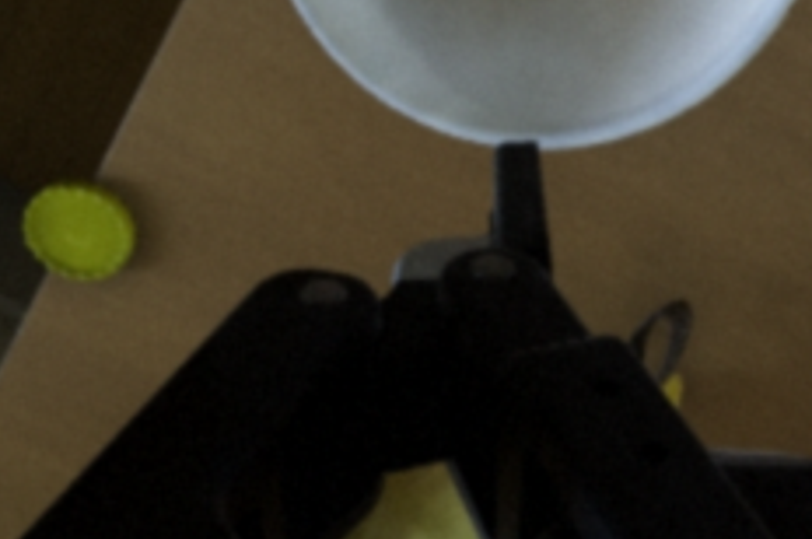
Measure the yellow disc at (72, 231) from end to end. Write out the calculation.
Physical size ≈ 3.4 cm
Endpoints: (25, 231), (132, 231)
Size in the image = 132 - 25 = 107 px
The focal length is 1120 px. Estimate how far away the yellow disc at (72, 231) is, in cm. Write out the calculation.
Depth = focal length · physical size / size in the image = 1120 · 3.4 / 107 = 35.6 cm
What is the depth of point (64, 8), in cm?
108.9
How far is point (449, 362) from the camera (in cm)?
12.1
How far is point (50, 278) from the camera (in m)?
0.352
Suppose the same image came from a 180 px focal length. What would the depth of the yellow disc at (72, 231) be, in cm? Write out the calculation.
Depth = focal length · physical size / size in the image = 180 · 3.4 / 107 = 5.7 cm
